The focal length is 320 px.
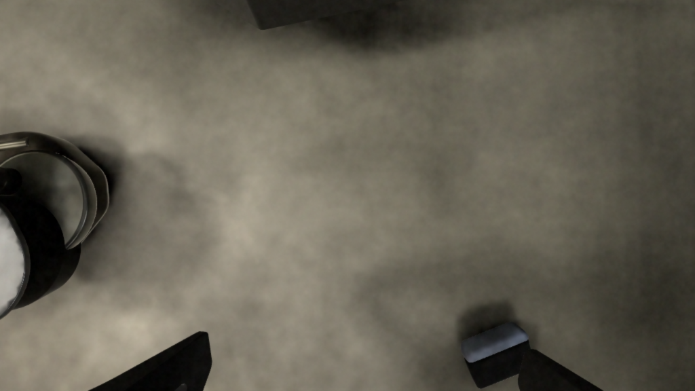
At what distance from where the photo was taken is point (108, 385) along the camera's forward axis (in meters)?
0.07

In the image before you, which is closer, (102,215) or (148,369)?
(148,369)

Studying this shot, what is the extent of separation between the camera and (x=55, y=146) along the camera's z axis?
0.472ft

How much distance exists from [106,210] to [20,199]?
3.3 centimetres

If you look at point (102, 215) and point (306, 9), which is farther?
point (102, 215)

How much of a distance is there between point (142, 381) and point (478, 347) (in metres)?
0.12

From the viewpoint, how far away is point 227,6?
122 mm

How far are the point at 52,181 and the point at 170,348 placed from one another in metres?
0.10

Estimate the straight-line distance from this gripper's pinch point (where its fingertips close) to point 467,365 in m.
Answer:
0.07

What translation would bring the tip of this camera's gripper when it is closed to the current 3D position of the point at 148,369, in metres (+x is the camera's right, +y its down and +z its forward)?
(-0.053, -0.010, -0.026)

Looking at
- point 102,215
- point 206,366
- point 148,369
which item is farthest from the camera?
point 102,215

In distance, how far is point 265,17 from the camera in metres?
0.12

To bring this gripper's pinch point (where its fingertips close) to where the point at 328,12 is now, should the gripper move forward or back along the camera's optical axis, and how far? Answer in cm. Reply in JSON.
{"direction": "forward", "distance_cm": 1.9}

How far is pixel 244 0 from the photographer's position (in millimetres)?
109

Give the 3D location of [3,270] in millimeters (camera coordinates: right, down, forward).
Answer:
(-120, 26, 111)

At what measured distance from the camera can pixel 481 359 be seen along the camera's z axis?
141 millimetres

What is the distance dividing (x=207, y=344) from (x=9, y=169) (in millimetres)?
113

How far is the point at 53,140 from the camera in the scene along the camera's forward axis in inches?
5.74

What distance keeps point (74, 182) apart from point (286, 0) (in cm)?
11.2

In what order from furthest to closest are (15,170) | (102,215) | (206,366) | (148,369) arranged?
(102,215)
(15,170)
(206,366)
(148,369)

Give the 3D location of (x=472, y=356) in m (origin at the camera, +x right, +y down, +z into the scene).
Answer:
(0.054, 0.070, 0.139)

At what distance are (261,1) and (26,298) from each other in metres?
0.14

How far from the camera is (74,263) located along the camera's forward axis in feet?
0.45

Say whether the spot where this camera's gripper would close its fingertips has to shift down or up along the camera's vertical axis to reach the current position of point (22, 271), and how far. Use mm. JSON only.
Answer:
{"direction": "up", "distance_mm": 25}

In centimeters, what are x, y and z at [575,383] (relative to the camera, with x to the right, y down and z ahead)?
(5.5, 4.6, 7.8)

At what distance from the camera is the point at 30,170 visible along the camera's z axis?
0.436ft
